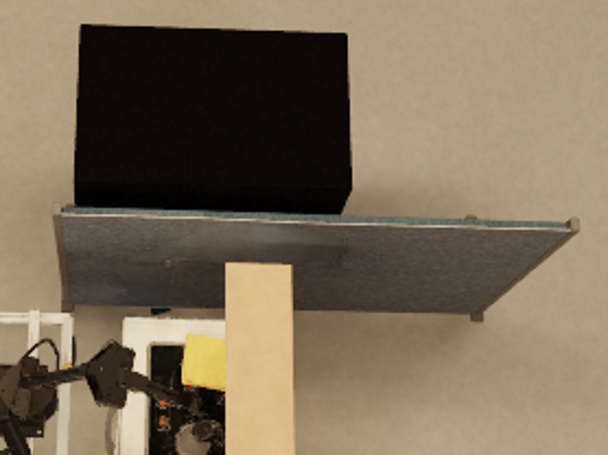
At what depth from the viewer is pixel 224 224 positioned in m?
2.892

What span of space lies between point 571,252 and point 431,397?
21.16 inches

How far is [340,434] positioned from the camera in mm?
3597

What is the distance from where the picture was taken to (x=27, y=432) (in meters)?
2.781

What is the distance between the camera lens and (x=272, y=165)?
2925 millimetres

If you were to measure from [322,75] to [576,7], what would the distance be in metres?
1.308

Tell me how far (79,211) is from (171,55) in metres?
0.378

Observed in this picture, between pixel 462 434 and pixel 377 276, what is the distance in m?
0.542

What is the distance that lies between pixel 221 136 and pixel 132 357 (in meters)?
0.593

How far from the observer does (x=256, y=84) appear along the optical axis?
2.978 meters

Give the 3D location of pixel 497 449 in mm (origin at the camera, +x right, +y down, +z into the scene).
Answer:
(465, 535, 3635)

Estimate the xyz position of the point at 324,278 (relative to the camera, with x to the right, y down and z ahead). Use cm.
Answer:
(4.6, 11.5, 334.9)

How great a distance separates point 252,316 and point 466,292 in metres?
1.083

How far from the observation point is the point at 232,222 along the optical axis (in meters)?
2.877

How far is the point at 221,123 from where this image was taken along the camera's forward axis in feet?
9.646

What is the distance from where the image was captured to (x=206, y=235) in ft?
9.751

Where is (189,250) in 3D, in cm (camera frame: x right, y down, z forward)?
(-24.1, 4.8, 309.2)

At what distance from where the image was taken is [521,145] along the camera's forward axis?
3910 mm
